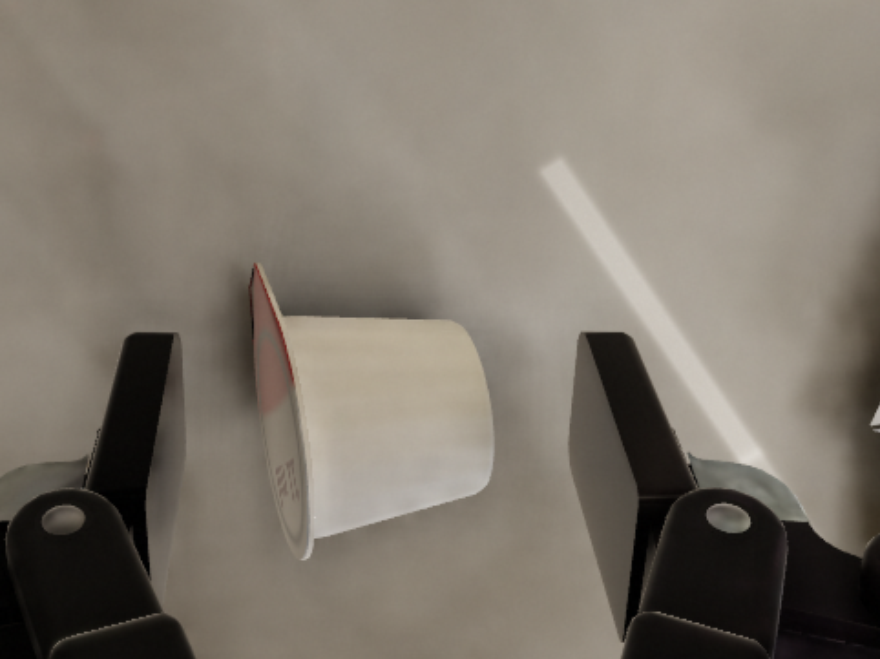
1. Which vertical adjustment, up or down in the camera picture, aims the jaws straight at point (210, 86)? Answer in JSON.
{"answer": "up"}
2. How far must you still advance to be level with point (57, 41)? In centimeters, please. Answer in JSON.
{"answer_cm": 1.7}
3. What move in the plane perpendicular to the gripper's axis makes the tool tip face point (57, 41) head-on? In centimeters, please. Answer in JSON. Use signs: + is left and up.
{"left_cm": 4.3, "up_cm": 4.3}
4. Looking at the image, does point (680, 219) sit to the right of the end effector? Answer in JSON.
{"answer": true}
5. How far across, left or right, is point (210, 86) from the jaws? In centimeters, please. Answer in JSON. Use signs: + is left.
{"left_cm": 2.2}
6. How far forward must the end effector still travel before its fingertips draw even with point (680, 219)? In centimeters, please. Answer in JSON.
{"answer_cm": 1.8}
